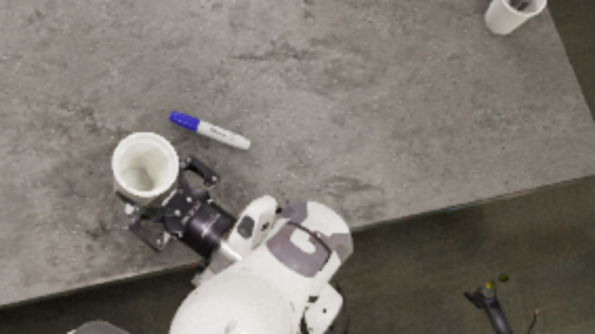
> quick check: the small white cup located at (501, 9) or the paper cup located at (156, 167) closer to cam?
[1] the paper cup
[2] the small white cup
[1]
> Find the distance between the spot at (539, 93) and the camera.
[1] 4.9 ft
[2] 6.9 ft
[1]
> Does the spot at (499, 318) appear closer to the camera than the spot at (486, 19) in this picture?
[1] Yes
[2] No
[1]
